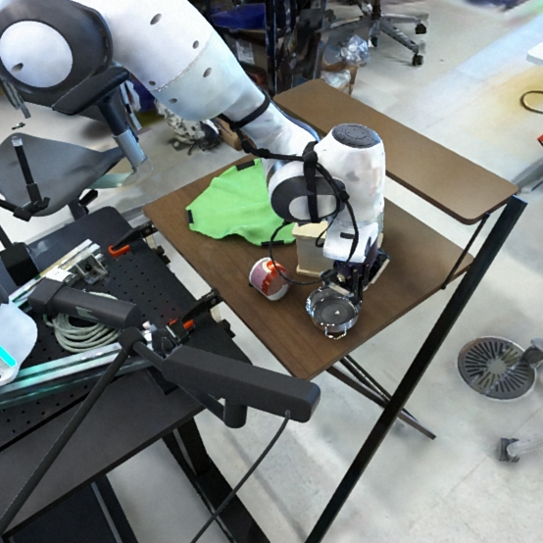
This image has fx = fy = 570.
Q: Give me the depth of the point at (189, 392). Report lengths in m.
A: approximately 0.71 m
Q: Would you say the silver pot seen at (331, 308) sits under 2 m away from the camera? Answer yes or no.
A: yes
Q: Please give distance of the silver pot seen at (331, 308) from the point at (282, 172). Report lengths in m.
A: approximately 0.34 m
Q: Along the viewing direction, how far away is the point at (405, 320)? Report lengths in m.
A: approximately 1.92 m
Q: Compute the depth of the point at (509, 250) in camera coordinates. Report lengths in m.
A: approximately 2.08 m
